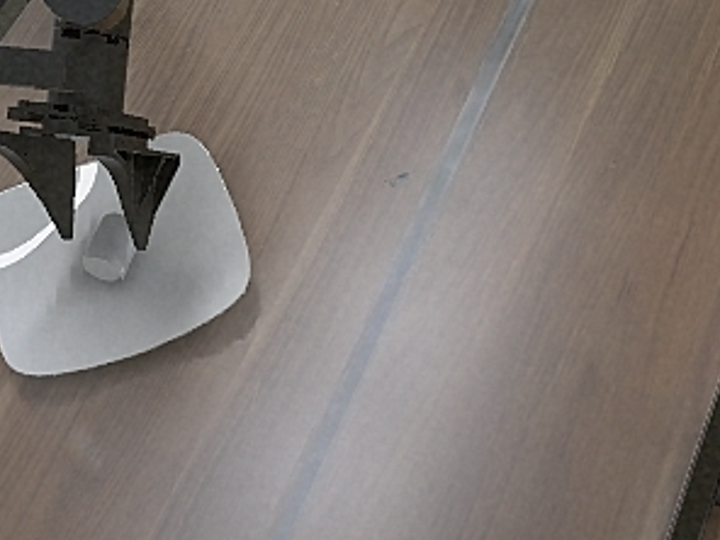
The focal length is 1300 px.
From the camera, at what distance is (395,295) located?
1023 mm

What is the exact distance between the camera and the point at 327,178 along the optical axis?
110.5cm

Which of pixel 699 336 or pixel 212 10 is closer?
pixel 699 336

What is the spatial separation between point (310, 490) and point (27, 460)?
0.735ft

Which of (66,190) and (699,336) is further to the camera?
(66,190)

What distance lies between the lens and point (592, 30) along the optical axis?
115.5 cm

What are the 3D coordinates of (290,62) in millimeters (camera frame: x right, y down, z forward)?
(-62, -187, 1192)

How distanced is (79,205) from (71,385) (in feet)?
0.57

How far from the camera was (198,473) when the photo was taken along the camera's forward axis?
3.145ft

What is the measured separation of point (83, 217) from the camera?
1.11 metres

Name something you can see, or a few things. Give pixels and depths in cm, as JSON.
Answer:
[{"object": "white bandage roll", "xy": [113, 261], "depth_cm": 104.6}]

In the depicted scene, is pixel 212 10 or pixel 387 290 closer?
pixel 387 290

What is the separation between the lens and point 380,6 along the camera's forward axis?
1.22 m

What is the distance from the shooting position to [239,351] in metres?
1.02

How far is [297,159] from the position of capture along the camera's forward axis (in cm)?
112.3

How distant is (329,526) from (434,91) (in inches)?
16.40

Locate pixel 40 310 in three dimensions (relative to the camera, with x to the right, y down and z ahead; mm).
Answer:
(-259, 33, 1062)

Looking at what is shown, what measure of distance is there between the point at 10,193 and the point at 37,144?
0.12 metres
